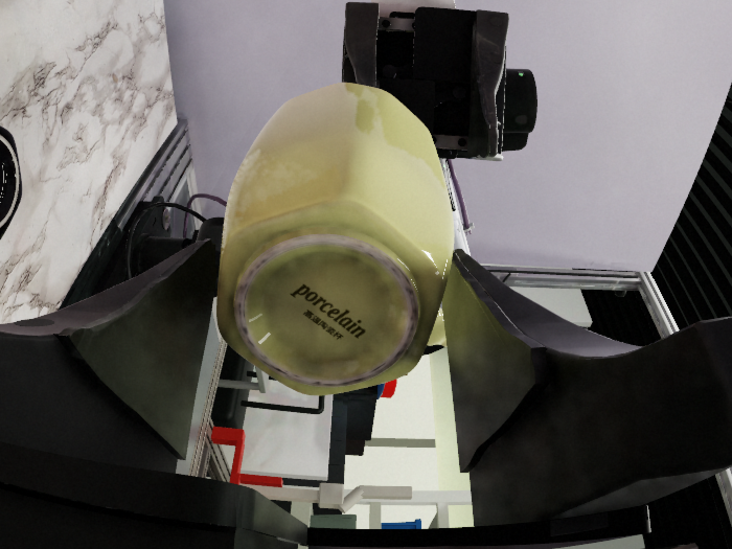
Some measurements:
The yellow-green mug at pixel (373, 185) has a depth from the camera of thirteen centimetres.
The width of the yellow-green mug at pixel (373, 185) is six centimetres.
